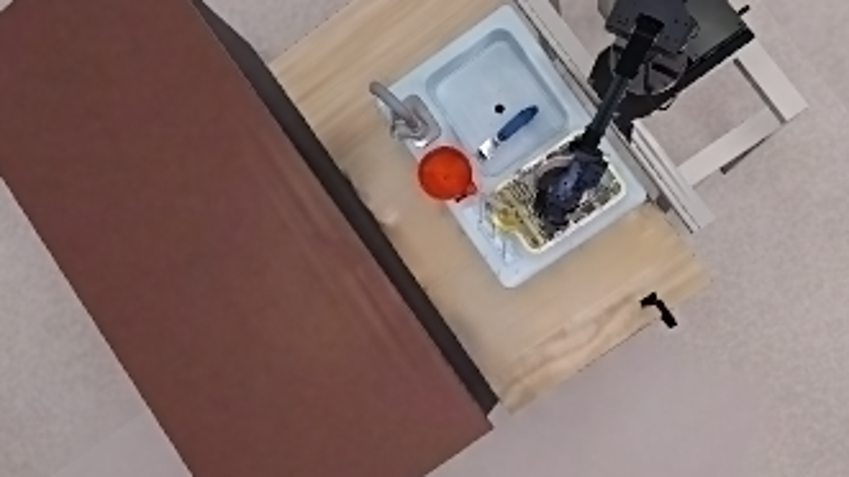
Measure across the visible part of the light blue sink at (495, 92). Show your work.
Real size ≈ 27.0 cm
Endpoints: (410, 150), (548, 57)
Apparent size = sqrt((548 - 410)^2 + (150 - 57)^2) = 166 px
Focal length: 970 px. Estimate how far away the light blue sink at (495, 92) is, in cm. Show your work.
Distance = focal length * real size / apparent size = 970 * 27.0 / 166 = 157.8 cm
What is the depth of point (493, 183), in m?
1.598
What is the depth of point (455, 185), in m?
1.610
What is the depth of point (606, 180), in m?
1.609
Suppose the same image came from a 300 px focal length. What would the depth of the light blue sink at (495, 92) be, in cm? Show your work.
Distance = focal length * real size / apparent size = 300 * 27.0 / 166 = 48.8 cm
